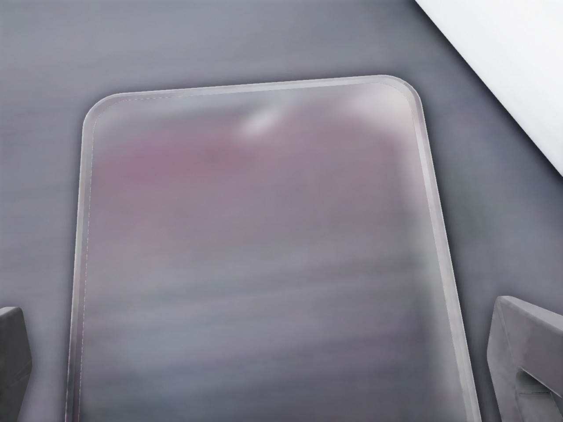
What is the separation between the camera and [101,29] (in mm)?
179

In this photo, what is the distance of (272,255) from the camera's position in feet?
0.455

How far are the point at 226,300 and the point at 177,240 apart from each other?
0.056ft

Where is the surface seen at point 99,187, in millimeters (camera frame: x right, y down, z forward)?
(-40, -5, 146)

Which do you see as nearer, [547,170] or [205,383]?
[205,383]

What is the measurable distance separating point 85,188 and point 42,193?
0.019 m

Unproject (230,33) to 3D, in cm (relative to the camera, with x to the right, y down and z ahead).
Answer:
(-1.4, -4.8, 17.8)

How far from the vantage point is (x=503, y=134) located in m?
0.163

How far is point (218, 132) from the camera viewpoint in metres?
0.151

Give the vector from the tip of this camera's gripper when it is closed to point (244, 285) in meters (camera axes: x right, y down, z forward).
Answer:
(-0.003, -0.008, 0.010)

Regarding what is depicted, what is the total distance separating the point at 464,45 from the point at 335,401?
90mm

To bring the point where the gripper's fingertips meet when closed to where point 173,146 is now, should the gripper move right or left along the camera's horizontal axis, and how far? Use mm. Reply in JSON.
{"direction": "left", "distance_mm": 20}

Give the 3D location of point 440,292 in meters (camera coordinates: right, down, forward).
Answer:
(0.032, 0.017, 0.135)

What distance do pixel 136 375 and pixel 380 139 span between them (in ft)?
0.239

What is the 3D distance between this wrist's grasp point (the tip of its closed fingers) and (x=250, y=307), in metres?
0.009

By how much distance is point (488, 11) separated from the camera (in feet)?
0.484

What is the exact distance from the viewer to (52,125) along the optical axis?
6.57 inches

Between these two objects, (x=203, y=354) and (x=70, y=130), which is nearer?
(x=203, y=354)

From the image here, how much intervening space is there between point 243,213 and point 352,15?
0.231 feet

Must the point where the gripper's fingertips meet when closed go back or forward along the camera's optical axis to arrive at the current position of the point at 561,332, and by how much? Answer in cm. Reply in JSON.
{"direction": "back", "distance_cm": 3.1}

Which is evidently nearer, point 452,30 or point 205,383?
point 205,383

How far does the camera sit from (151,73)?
6.80 inches

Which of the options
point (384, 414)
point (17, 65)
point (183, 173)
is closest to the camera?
point (384, 414)

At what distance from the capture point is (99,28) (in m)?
0.179

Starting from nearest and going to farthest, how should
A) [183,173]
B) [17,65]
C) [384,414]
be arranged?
[384,414]
[183,173]
[17,65]

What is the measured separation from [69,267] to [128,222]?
0.81 inches

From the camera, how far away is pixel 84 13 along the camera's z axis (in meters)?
0.181
